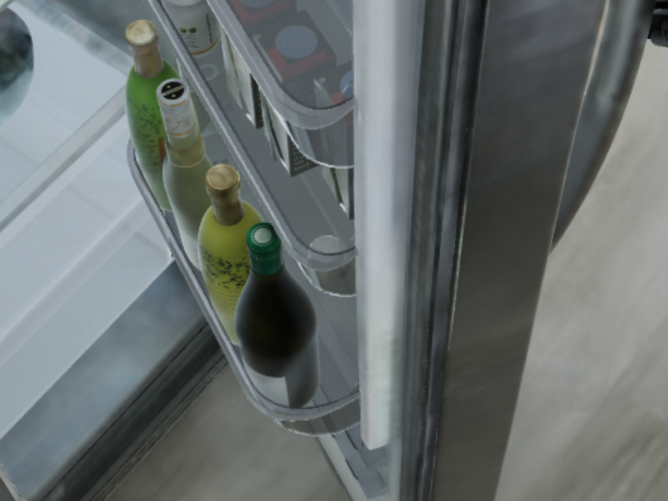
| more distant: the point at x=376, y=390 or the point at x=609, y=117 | point at x=376, y=390 |
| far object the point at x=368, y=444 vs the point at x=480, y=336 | point at x=368, y=444 |
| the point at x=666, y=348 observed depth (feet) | 6.7 |
